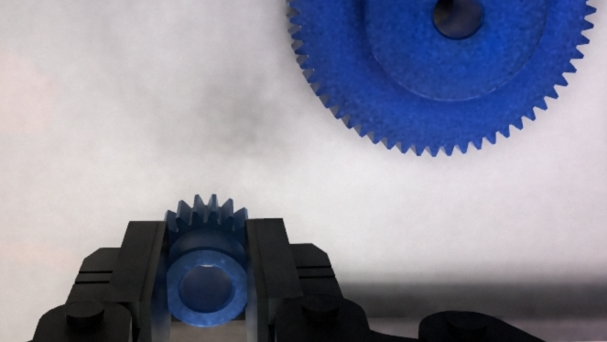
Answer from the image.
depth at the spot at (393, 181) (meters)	0.195
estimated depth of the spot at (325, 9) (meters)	0.174
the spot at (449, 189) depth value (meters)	0.197
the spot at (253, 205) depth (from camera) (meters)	0.194
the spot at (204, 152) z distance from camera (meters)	0.190
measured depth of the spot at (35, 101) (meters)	0.183
